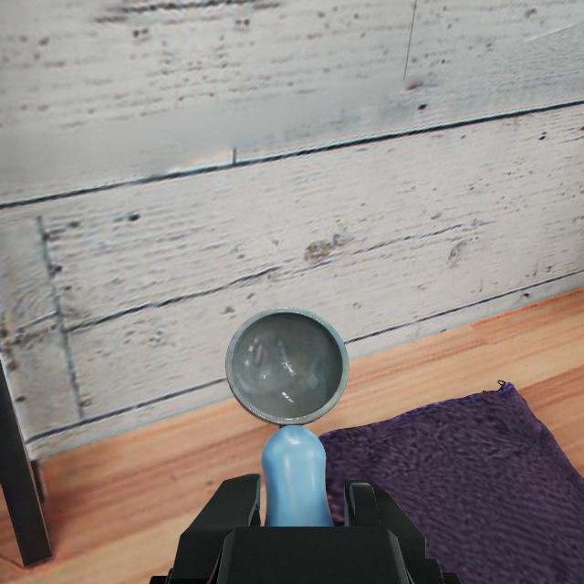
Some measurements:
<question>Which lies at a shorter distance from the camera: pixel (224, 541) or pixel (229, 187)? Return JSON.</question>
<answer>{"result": "pixel (224, 541)"}</answer>
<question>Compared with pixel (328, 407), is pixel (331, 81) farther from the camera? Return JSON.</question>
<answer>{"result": true}</answer>
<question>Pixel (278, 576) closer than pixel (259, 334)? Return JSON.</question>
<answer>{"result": true}</answer>
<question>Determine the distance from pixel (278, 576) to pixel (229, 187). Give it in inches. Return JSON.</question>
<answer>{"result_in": 6.5}</answer>
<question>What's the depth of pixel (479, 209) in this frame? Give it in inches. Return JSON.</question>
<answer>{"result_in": 12.0}</answer>
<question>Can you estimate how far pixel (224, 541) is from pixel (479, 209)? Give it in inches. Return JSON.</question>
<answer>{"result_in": 9.3}</answer>
